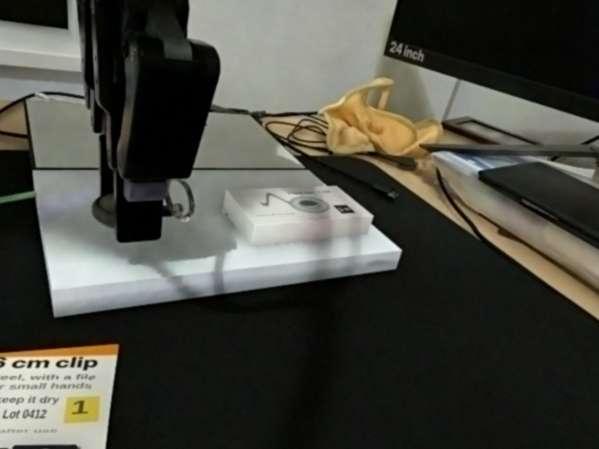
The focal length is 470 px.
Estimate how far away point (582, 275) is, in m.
0.39
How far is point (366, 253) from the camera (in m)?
0.31
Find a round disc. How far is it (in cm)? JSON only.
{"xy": [168, 211], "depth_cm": 24.8}
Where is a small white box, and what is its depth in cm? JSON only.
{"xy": [271, 225], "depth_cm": 28.6}
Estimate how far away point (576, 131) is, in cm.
76.2
